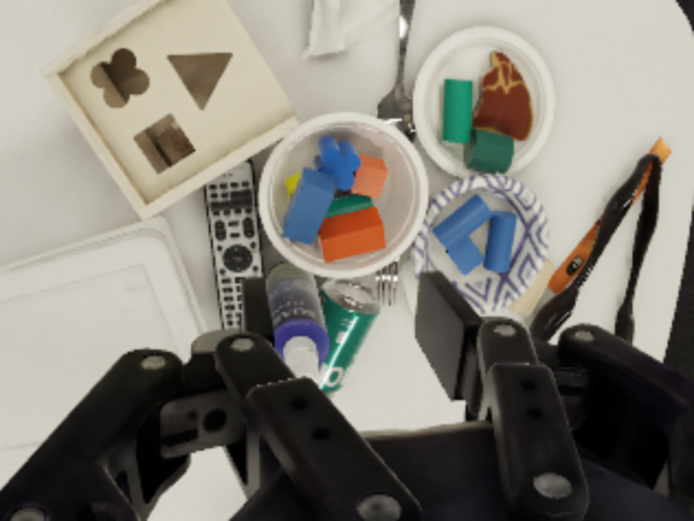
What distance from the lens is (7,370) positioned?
1.583ft

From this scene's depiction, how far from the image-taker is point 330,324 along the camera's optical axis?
22.70 inches

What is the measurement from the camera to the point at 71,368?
490 mm

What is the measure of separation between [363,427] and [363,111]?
372 mm

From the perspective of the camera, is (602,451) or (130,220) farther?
(130,220)

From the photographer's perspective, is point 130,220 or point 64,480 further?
point 130,220

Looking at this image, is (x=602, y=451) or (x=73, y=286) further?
(x=73, y=286)

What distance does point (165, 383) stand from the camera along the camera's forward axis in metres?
0.107

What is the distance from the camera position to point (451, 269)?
25.14 inches

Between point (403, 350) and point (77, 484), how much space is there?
1.993ft

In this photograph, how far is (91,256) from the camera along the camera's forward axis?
0.449 metres

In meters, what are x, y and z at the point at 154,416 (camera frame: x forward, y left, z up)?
(0.111, 0.037, -0.031)

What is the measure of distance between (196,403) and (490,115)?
0.517 m

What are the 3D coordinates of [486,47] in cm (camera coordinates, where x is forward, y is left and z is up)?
(55.2, -14.2, 20.6)

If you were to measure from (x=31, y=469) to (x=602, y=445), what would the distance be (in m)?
0.119

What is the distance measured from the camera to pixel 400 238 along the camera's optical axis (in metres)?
0.560

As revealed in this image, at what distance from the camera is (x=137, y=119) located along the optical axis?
41.2 centimetres

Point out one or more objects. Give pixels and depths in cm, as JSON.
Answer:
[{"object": "wooden shape sorter cube", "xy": [227, 102], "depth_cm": 41.8}, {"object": "white plate", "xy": [460, 56], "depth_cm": 55.4}, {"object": "red block", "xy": [363, 231], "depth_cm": 54.3}, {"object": "blue block", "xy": [312, 181], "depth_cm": 51.0}]
